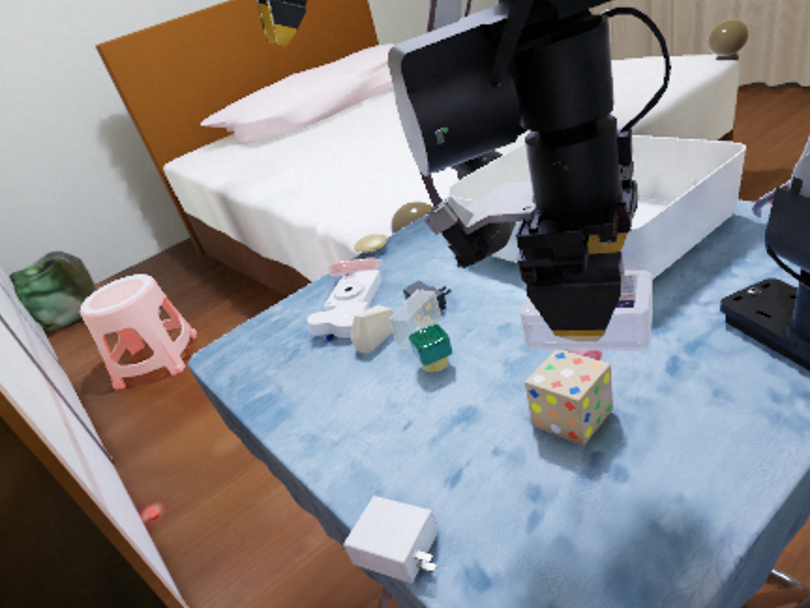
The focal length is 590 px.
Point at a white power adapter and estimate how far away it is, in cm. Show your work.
Position in the image: (387, 526)
Endpoints: (356, 525), (429, 549)
Span in pixels = √((429 - 356)² + (549 - 525)²) = 77 px
True span ≈ 6.2 cm
Distance = focal length · true span / span in pixels = 590 · 6.2 / 77 = 47.5 cm
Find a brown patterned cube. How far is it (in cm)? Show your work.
Position in the image: (555, 396)
Endpoints: (528, 378), (611, 410)
Span in pixels = √((611 - 528)² + (410 - 378)²) = 89 px
True span ≈ 8.6 cm
Distance = focal length · true span / span in pixels = 590 · 8.6 / 89 = 57.0 cm
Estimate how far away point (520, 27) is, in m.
0.298
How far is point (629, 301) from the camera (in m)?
0.422
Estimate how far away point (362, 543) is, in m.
0.474
